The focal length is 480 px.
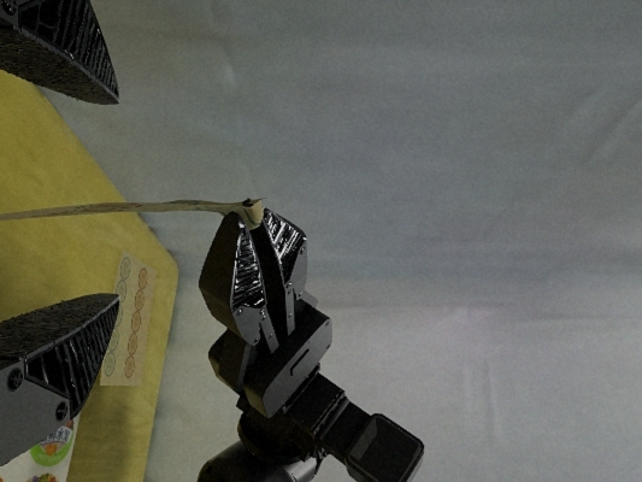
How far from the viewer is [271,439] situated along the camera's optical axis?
434 mm

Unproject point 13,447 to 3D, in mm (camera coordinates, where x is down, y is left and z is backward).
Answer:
(50, 75, -115)

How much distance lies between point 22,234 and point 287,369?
25.1cm

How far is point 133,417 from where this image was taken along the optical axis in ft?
2.025

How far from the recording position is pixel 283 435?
42.8 centimetres

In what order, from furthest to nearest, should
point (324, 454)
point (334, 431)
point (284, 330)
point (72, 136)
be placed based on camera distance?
point (72, 136), point (324, 454), point (334, 431), point (284, 330)

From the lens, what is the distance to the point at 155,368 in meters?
0.691

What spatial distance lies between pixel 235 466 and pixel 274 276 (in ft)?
0.741

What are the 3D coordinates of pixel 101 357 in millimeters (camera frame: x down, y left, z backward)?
(39, 74, -161)

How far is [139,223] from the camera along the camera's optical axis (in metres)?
0.622

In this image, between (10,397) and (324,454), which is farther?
(324,454)

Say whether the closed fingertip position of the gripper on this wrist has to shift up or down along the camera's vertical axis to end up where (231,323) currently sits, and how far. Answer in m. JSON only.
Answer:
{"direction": "down", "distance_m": 0.065}

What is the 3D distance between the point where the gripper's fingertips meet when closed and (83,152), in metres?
0.342

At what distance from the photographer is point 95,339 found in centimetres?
15.6

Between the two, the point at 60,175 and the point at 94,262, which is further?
the point at 94,262

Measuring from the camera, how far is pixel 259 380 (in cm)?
32.6

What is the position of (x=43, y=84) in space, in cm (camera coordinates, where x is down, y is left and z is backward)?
(-5.1, 9.1, -15.5)

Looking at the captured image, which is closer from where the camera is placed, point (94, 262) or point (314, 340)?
point (314, 340)

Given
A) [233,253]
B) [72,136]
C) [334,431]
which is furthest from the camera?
[72,136]

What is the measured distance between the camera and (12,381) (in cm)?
11.2

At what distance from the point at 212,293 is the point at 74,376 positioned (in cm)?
13.0

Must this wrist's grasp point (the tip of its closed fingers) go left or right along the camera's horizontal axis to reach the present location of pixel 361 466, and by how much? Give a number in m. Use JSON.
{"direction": "right", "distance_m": 0.111}

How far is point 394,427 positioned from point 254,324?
14.8 cm

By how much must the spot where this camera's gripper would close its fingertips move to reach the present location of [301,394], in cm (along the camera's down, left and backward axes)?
(14.0, -6.6, -19.5)

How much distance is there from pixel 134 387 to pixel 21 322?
1.719ft

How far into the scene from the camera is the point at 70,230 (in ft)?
1.523

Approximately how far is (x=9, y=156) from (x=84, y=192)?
115mm
